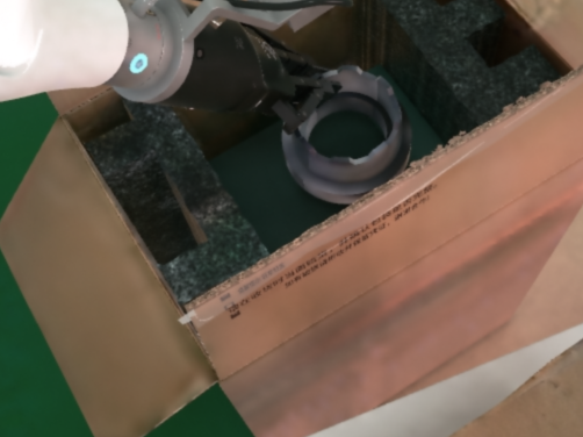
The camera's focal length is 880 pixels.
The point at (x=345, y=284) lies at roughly 0.66 meters from the camera.
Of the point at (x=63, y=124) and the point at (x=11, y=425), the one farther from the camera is the point at (x=11, y=425).
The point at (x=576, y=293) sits 1.30 meters from the camera.
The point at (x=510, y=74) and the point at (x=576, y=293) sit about 0.62 meters from each other.
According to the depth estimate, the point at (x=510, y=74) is 0.78 meters from the camera.
